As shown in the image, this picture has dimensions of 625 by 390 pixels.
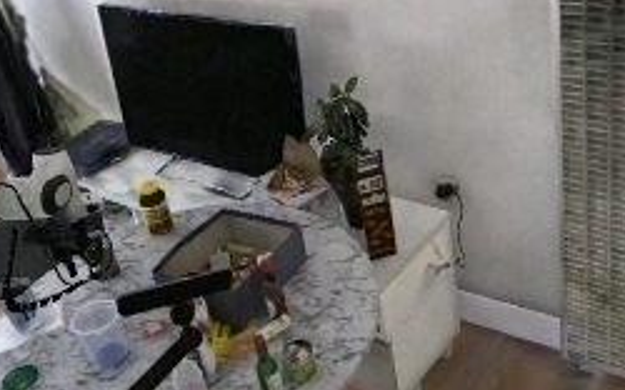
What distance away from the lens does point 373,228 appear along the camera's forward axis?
2.265 m

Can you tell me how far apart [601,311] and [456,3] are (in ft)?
3.343

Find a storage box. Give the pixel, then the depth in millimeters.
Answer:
(288, 253), 2059 millimeters

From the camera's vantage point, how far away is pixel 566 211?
220.1 centimetres

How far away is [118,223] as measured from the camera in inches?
124.25

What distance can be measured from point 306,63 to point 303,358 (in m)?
1.258

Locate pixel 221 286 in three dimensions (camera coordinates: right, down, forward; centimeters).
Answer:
(-13.5, 13.5, 116.9)

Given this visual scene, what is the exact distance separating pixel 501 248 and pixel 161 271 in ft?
3.909

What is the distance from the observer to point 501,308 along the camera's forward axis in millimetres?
2768

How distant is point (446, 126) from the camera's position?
2.494 metres

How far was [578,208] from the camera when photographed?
2164 mm

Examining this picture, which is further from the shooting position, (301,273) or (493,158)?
(493,158)

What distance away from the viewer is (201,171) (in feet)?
9.757

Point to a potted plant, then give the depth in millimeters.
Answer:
[336,118], 2223 millimeters

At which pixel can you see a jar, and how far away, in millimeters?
(153, 221), 2354 millimeters

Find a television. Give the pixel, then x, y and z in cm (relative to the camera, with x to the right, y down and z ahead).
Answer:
[166, 73], at (-53.4, -44.5, 282.9)

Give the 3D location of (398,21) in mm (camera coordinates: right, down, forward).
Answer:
(271, -545, 2383)

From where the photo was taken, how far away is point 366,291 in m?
1.996

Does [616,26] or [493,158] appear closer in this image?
[616,26]

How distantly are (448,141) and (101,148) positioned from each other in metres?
1.507

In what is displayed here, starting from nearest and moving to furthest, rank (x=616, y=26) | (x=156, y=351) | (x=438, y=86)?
(x=616, y=26), (x=156, y=351), (x=438, y=86)
